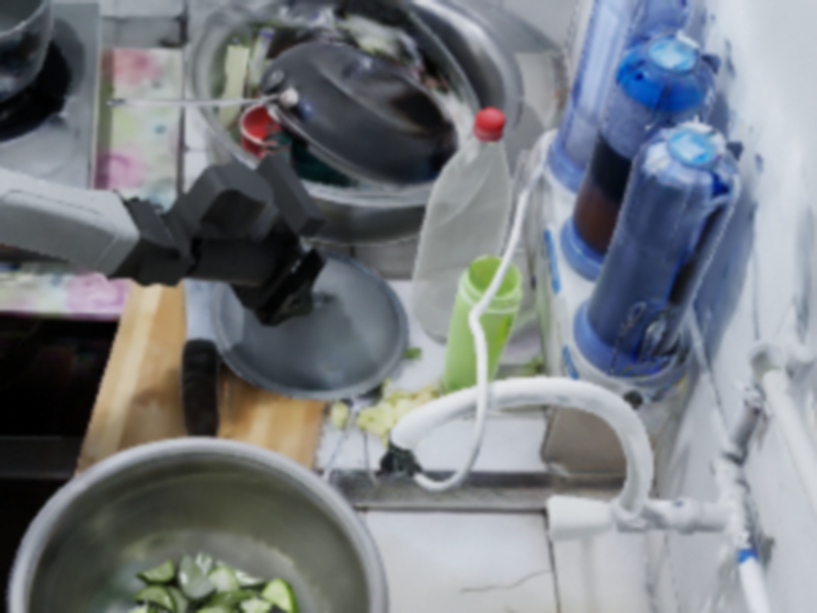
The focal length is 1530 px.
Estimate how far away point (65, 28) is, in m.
1.857
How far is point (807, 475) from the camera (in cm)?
114.9
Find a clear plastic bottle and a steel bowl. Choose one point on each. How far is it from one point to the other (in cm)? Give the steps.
Clear plastic bottle: pixel (480, 194), depth ≈ 154.7 cm
Steel bowl: pixel (333, 571), depth ≈ 146.7 cm
Gap across the image ≈ 40.2 cm
Depth gap = 154.7 - 146.7 = 8.0 cm
Total distance = √(gap across the image² + depth gap²) = √(40.2² + 8.0²) = 41.0 cm
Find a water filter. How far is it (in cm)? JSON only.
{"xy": [649, 226], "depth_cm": 133.5}
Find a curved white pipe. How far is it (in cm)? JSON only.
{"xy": [587, 397], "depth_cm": 117.1}
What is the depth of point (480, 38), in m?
1.847
